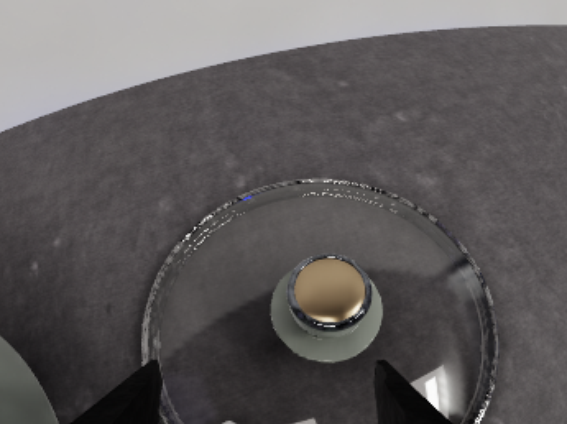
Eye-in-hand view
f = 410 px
range to the spot at pixel (112,299) (centimetres): 28
the spot at pixel (46,168) depth estimate (centimetres): 36
nearer to lens (the spot at pixel (288,46) / the spot at pixel (32,40)): spot at pixel (32,40)
line length the spot at pixel (424,408) to the spot at pixel (395,148) (centimetres): 29
the spot at pixel (395,148) camera range (centimetres): 36
distance from camera to the spot at pixel (424,408) (centimetres): 9
the spot at pixel (23,18) depth estimate (centimetres): 33
